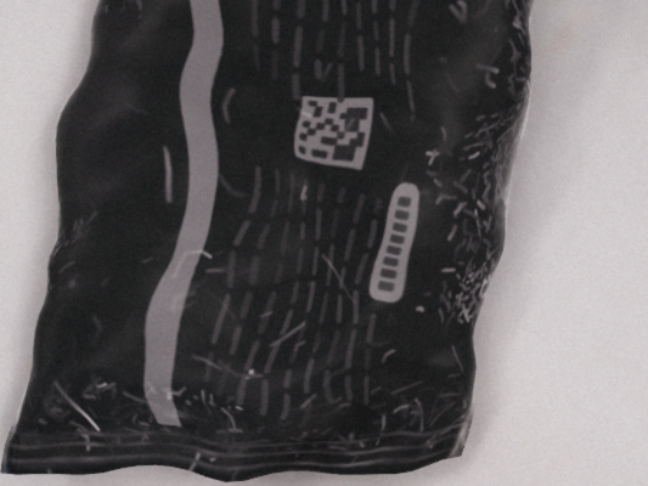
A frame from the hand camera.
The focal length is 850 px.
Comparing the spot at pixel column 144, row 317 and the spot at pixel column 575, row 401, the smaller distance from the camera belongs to the spot at pixel column 144, row 317.
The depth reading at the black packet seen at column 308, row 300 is 14 cm.
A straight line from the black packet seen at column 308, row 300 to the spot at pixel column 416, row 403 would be 3 cm long.
